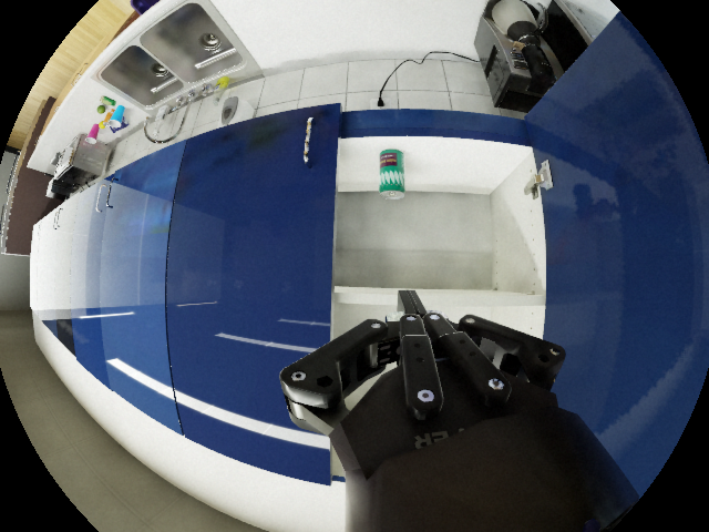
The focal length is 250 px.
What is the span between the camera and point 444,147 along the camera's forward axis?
481mm

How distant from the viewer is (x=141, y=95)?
84.6 cm

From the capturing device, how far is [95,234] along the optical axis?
0.61 metres

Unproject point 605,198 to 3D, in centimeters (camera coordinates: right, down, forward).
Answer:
(35.9, -9.6, 22.7)

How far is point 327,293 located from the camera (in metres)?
0.44

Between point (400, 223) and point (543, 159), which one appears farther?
point (400, 223)

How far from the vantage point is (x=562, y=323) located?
1.071ft

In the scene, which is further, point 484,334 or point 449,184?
point 449,184

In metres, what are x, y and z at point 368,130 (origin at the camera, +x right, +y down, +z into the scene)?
(0.028, -0.276, 0.466)

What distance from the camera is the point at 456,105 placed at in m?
0.77

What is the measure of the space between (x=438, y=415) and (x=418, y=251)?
0.72m

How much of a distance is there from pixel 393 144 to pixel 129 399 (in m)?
1.12

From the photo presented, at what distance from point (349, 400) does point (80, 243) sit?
1320mm

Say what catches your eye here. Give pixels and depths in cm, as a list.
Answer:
- green soda can (388, 188): 50.1 cm
- blue cupboard door (223, 333): 46.9 cm
- coffee equipment (514, 30): 42.3 cm

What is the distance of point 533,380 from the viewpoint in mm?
81

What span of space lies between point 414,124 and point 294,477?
0.81m

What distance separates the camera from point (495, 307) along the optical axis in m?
0.67
